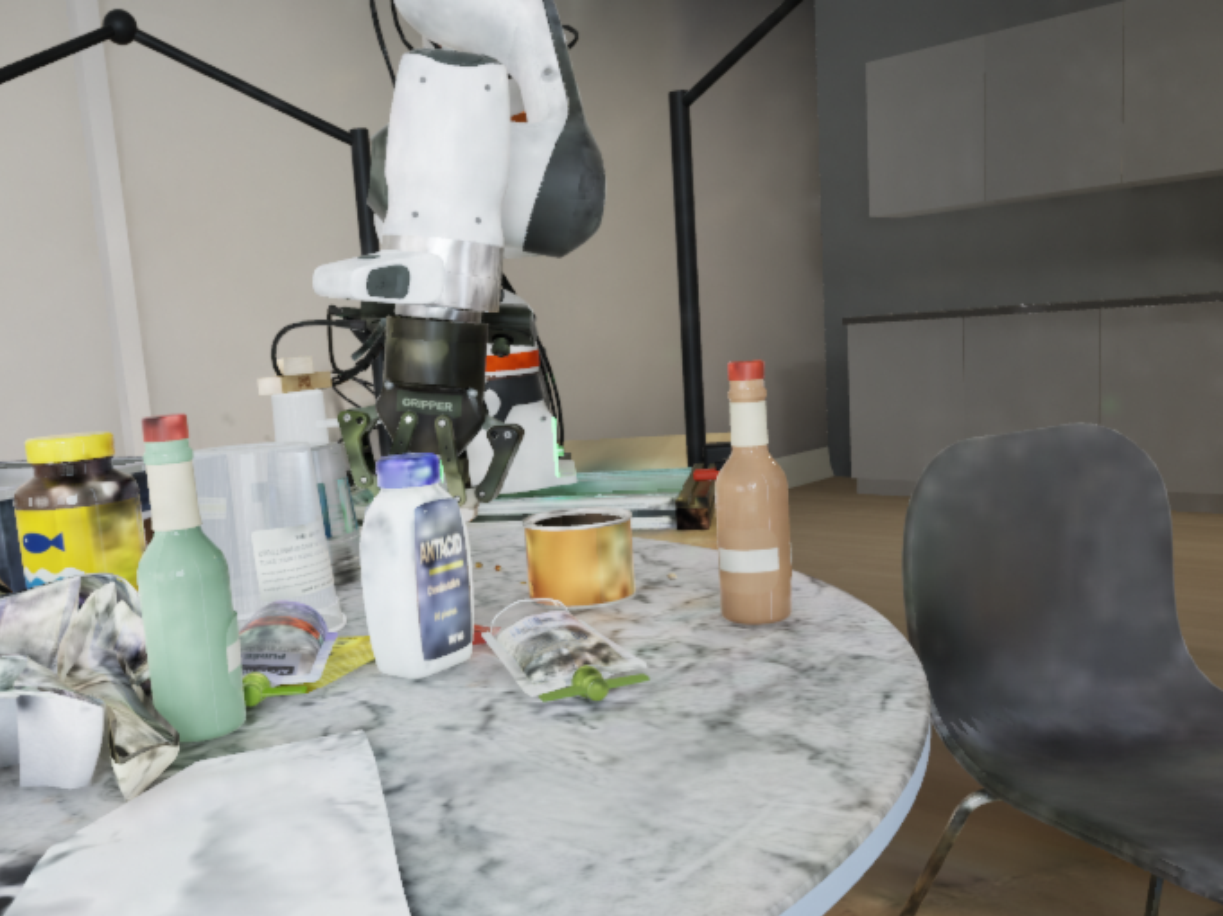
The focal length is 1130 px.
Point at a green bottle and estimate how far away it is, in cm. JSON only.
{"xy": [198, 710], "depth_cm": 60.9}
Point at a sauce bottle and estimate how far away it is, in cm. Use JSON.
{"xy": [749, 563], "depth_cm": 75.4}
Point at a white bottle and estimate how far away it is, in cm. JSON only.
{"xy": [422, 528], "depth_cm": 68.6}
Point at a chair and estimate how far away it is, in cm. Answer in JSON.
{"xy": [1051, 636], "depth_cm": 137.1}
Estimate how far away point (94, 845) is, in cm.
46.6
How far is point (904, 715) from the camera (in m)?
0.578
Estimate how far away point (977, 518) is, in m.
1.317
